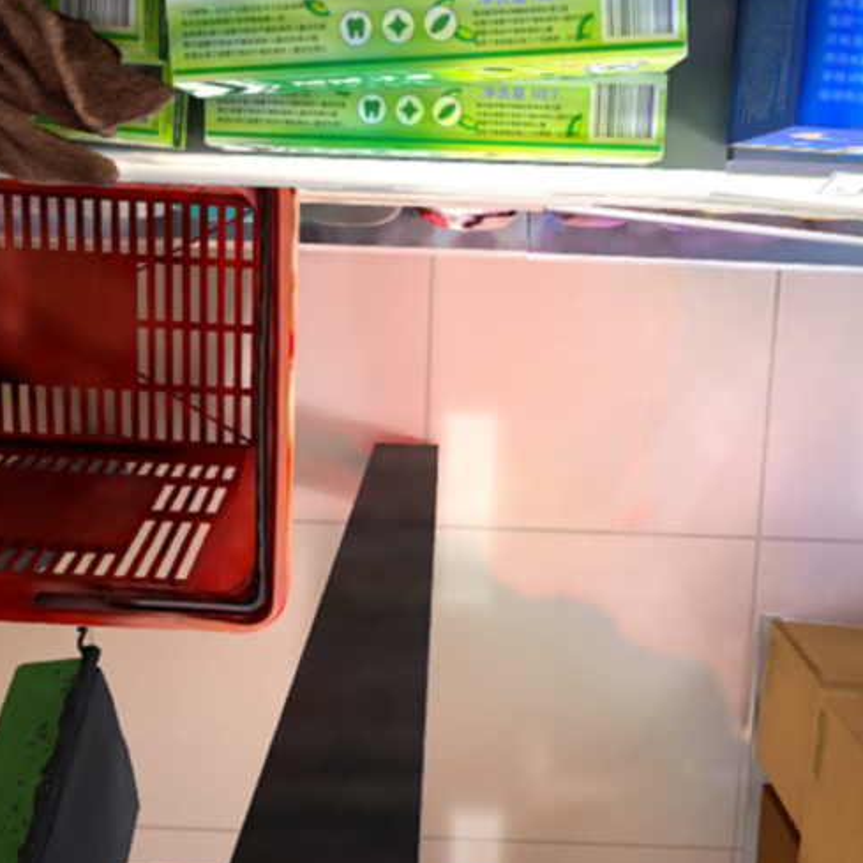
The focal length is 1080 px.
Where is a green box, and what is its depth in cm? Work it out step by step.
Position in the image: (348, 119)
Opposite edges: (206, 143), (665, 117)
Size in the image = sqrt((665 - 206)^2 + (143 - 117)^2) = 460 px
True size: about 18.7 cm
Distance = focal length * true size / size in the image = 1080 * 18.7 / 460 = 43.9 cm
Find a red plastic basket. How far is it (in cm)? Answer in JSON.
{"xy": [67, 302], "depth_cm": 93.0}
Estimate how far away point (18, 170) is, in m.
0.462
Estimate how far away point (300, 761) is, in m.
0.775
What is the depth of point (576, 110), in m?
0.438
